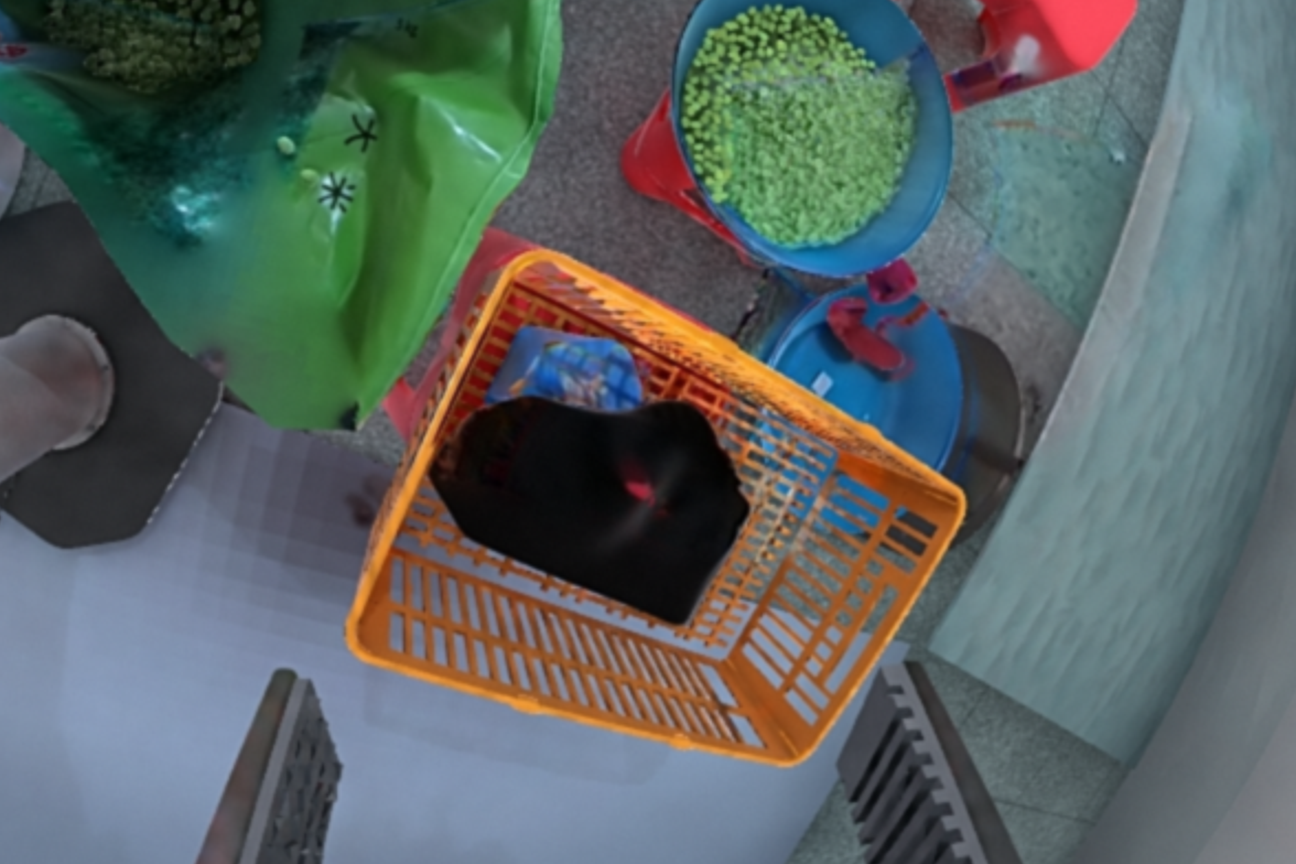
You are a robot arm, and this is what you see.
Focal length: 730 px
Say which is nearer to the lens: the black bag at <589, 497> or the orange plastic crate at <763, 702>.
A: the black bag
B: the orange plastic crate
A
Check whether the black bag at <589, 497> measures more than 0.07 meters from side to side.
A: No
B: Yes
B
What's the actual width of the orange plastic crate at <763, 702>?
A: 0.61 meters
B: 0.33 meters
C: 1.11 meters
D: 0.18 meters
B
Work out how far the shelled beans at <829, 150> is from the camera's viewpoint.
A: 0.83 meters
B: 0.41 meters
A
